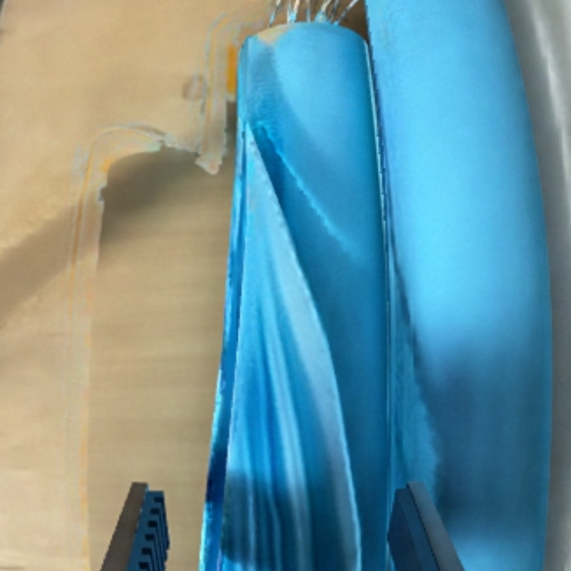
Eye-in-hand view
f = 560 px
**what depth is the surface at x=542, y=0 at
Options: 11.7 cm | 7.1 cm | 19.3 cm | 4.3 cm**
19.3 cm

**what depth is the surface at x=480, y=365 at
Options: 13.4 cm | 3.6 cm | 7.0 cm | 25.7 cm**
13.4 cm

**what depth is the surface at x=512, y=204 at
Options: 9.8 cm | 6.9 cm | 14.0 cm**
14.0 cm

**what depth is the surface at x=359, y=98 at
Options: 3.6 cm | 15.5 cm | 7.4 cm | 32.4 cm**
15.5 cm

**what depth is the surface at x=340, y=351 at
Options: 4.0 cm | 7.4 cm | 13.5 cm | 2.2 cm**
13.5 cm

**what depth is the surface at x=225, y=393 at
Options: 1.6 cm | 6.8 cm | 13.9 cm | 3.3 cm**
13.9 cm

